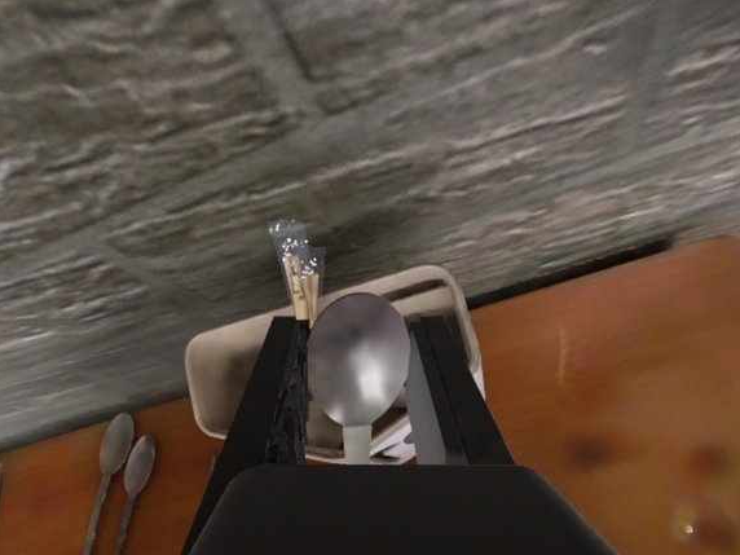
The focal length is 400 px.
From the camera's viewpoint, is the long steel spoon located at (137, 475) closer in than the spot at pixel (437, 347)? Format: JSON
Answer: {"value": false}
What depth would a depth sensor at the camera report for the silver metal spoon located at (360, 342)? Answer in metres. Format: JSON
Answer: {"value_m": 0.118}
Looking at this photo, what's the depth of the spot at pixel (175, 38)? Answer in metres. Format: JSON
Answer: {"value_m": 0.147}
Which is at a greater distance from the camera, the spot at pixel (18, 359) or the spot at pixel (697, 488)? Format: JSON
Answer: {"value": "spot at pixel (18, 359)"}
